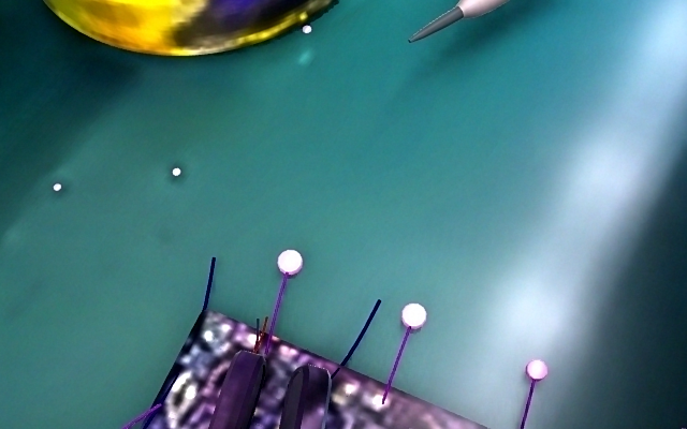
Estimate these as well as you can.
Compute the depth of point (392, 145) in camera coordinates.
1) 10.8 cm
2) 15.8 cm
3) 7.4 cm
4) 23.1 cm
2
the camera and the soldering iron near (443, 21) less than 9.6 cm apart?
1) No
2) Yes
1
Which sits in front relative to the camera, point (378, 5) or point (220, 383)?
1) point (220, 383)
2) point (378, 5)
1
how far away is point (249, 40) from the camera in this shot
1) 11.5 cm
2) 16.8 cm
2
